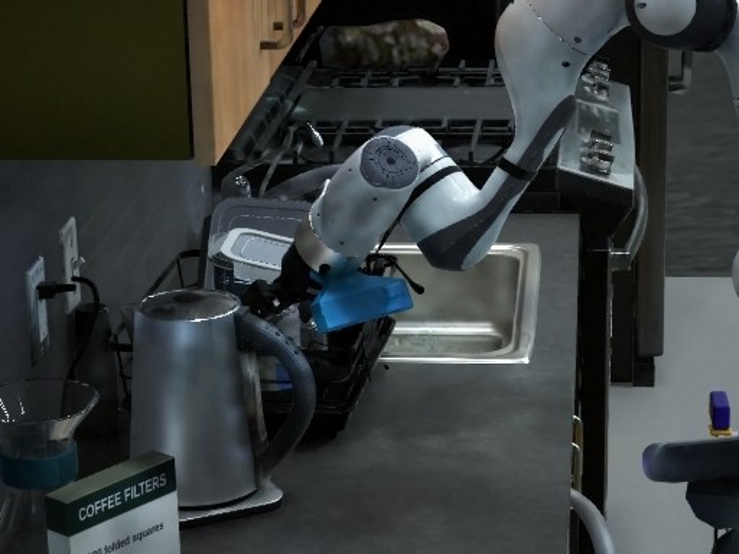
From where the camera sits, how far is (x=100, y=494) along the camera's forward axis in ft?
7.007

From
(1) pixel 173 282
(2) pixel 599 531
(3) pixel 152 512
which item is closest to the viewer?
(3) pixel 152 512

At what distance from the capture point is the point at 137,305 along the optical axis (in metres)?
2.458

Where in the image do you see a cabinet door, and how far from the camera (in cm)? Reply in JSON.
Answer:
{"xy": [227, 54], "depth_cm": 202.9}

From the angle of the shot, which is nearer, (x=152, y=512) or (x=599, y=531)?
(x=152, y=512)

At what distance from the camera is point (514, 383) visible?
9.415ft

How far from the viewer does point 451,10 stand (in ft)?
14.336

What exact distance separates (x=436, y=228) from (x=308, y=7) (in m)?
0.311

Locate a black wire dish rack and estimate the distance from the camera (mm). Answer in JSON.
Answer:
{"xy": [328, 354], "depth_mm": 2624}

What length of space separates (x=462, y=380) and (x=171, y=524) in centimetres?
74.9

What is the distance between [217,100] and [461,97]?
207.8 cm

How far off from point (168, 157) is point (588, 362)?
6.060 feet

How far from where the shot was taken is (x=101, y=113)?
1.968m

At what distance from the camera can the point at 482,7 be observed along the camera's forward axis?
436.1cm

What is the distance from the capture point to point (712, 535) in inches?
176.17

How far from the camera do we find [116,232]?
2.950m

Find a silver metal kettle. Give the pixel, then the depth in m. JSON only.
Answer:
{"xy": [168, 331], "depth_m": 2.405}

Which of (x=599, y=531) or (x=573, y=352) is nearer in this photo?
(x=599, y=531)

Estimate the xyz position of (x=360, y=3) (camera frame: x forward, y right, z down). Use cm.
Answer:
(438.3, -1.9, -54.6)

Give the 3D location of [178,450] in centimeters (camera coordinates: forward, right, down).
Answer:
(243.3, -21.2, 19.3)
